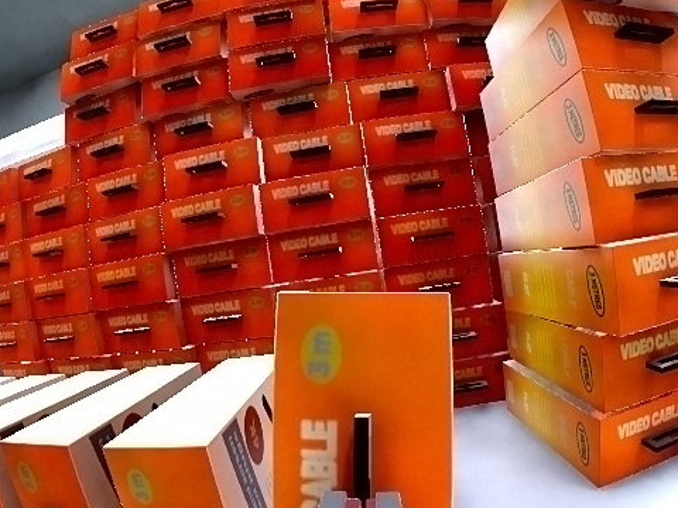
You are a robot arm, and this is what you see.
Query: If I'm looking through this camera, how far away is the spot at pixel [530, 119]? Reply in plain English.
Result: The depth is 26 centimetres.
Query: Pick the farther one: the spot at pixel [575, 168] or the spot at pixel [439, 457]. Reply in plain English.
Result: The spot at pixel [575, 168], I'd say.
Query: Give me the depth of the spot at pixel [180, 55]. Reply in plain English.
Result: Maybe 40 centimetres.
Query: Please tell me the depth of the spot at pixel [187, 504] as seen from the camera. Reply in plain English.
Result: Its depth is about 13 centimetres.
